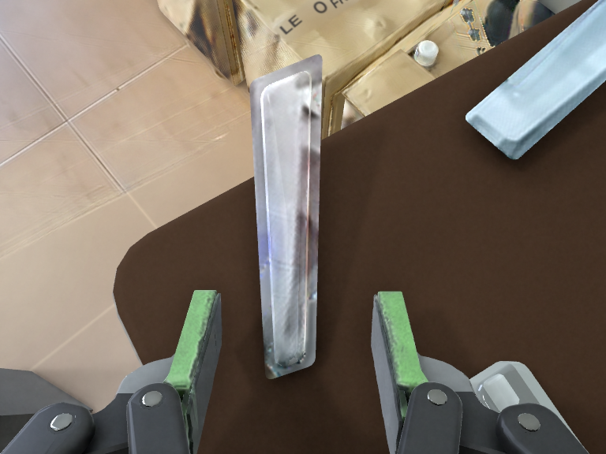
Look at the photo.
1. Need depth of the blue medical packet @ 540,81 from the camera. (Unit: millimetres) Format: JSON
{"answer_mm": 194}
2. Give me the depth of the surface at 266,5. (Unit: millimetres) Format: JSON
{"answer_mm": 782}
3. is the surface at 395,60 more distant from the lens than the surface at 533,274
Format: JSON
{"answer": true}
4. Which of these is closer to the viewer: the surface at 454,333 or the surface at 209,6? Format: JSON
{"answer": "surface at 454,333"}
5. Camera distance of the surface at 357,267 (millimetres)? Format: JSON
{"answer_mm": 188}
